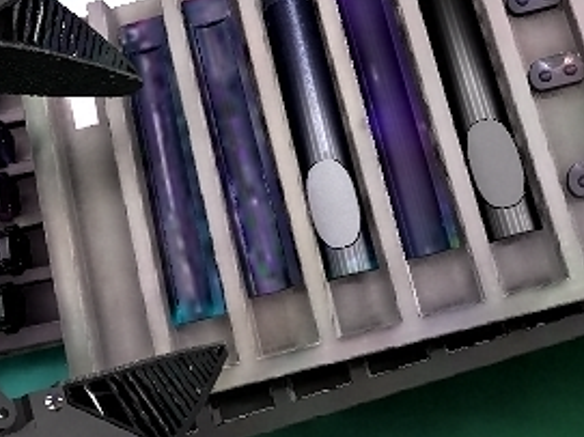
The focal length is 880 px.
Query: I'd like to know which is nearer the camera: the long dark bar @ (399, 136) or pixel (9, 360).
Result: long dark bar @ (399, 136)
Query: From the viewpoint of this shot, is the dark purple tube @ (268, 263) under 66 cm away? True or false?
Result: True.
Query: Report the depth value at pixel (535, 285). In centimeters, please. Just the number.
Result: 34.1
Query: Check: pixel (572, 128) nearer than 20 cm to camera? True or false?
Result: False.
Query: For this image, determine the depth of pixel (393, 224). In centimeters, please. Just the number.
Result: 34.2
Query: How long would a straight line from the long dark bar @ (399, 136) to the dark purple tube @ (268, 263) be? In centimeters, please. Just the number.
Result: 7.3
